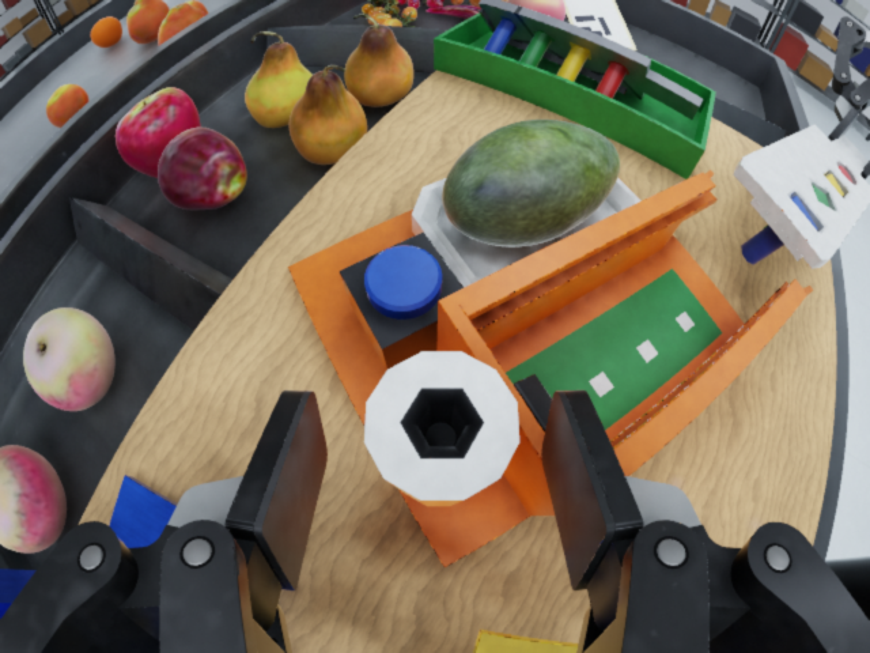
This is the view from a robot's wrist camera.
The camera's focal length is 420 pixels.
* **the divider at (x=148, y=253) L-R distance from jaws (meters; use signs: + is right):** -0.223
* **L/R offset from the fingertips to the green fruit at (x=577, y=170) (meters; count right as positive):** 0.061
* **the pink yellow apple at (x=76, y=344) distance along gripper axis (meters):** 0.113
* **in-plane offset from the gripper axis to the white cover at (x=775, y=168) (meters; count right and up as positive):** 0.170, 0.061
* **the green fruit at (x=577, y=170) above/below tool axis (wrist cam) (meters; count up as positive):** 0.043
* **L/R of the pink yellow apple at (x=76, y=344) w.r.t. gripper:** left
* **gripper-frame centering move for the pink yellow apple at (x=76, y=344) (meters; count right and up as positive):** -0.254, -0.054
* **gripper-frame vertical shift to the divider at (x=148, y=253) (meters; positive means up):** -0.017
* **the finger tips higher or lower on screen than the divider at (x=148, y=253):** lower
